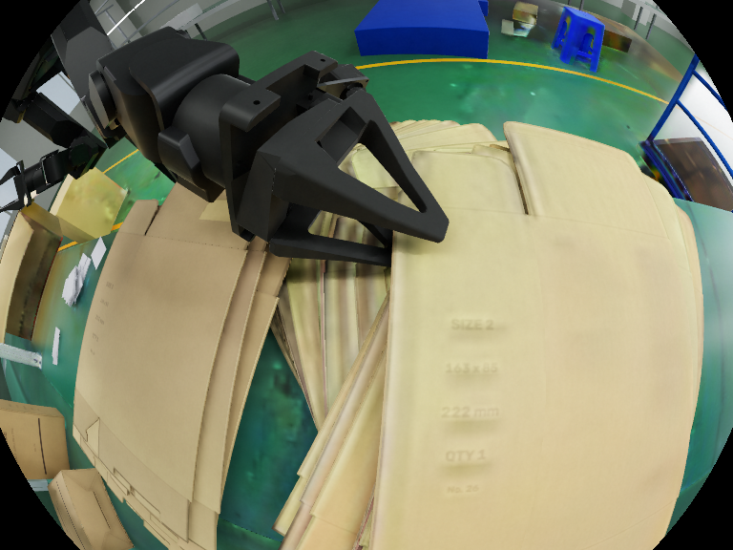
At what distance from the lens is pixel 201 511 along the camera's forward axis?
0.441 feet

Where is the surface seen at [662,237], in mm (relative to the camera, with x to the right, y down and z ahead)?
(250, -32, 131)

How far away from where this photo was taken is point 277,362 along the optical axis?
24.9cm

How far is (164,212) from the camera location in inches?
9.67

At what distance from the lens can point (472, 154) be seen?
0.17m

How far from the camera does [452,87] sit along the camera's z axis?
134.8 centimetres

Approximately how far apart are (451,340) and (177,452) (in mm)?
227

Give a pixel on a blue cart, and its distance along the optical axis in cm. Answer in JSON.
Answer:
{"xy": [648, 158], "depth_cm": 76.6}

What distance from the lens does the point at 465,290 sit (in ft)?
0.45

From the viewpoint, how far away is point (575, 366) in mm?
113

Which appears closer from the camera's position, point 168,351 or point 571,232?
point 571,232

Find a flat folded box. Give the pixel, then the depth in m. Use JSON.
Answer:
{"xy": [379, 331], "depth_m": 0.164}

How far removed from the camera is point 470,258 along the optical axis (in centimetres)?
14.2

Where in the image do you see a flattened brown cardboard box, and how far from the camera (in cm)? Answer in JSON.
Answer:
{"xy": [141, 371], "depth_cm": 18.0}

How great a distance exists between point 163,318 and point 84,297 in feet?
1.58

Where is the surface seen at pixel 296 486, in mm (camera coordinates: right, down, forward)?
(-46, 138, 137)

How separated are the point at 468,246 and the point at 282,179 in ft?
0.34

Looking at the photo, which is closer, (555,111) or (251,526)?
(251,526)

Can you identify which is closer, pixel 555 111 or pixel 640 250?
pixel 640 250

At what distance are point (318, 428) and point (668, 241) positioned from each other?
0.33 m
